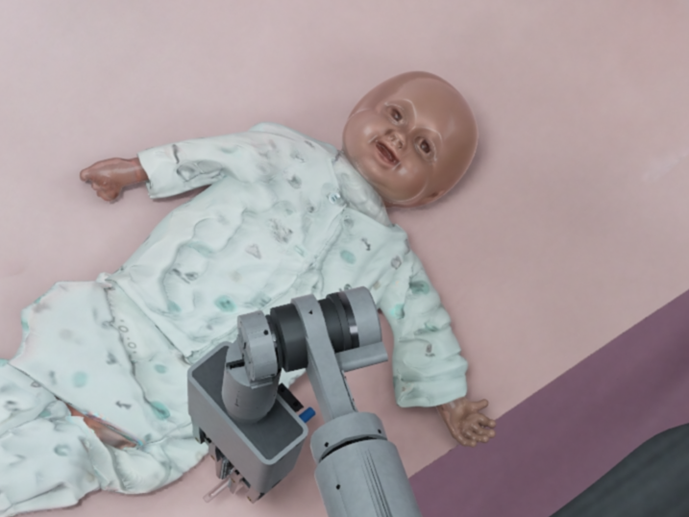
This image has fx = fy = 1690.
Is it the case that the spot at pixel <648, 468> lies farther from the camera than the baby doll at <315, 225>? Yes.
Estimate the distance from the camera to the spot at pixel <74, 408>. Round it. About 1.5 meters.
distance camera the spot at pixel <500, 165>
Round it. About 1.7 meters.
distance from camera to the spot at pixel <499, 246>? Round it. About 1.6 meters.
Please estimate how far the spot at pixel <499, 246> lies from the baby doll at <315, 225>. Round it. About 0.2 meters.
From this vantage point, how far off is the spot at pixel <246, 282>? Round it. About 1.5 meters.
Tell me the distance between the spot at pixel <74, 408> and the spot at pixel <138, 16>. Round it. About 0.4 meters.
